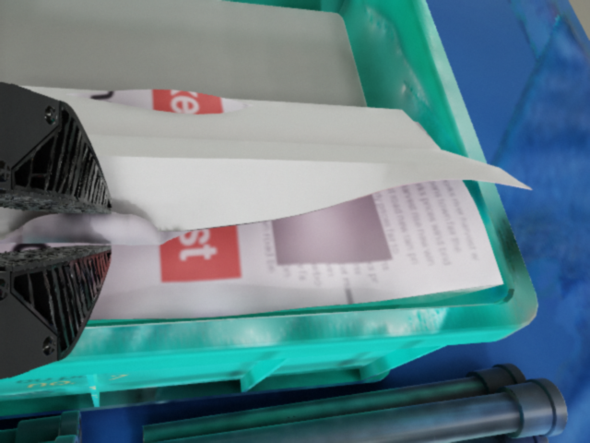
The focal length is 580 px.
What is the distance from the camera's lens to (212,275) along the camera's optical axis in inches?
9.79

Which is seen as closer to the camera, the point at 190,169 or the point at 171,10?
the point at 190,169

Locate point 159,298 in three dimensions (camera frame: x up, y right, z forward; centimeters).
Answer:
(-3.2, -5.6, 23.7)

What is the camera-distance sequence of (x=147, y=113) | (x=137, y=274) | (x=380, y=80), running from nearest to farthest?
(x=137, y=274)
(x=147, y=113)
(x=380, y=80)

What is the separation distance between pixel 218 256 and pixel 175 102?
8.1 centimetres

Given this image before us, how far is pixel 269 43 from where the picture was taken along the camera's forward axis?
37.2 centimetres

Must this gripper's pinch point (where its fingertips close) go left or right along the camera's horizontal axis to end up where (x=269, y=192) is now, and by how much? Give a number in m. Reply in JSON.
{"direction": "right", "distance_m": 0.058}

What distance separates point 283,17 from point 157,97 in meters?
0.15

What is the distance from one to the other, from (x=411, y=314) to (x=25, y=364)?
162 millimetres

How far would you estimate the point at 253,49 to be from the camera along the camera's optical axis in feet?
1.20

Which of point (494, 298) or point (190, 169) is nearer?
point (190, 169)

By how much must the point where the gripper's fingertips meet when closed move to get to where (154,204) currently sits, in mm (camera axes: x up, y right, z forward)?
(9, 17, 9)

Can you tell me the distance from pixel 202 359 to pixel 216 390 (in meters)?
0.13

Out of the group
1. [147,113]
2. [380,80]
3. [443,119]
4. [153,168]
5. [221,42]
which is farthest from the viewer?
[380,80]

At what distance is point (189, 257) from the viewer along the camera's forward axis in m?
0.25

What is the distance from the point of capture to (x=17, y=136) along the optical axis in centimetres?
13.2

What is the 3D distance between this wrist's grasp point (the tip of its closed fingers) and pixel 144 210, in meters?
0.02

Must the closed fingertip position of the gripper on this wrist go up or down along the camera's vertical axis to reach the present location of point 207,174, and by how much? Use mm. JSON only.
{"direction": "up", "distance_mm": 20}

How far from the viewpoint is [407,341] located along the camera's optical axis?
0.25 m

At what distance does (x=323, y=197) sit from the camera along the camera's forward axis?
0.22 meters

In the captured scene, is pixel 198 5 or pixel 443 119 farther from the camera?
pixel 198 5

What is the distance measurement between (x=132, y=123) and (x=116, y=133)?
0.01 m

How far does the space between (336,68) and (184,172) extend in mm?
199

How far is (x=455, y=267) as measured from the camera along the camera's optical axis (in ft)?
0.88

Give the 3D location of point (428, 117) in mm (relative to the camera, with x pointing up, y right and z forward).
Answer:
(61, 79, 340)

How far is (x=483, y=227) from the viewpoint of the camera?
0.911 ft

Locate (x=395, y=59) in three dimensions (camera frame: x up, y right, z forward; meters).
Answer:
(0.106, 0.066, 0.377)
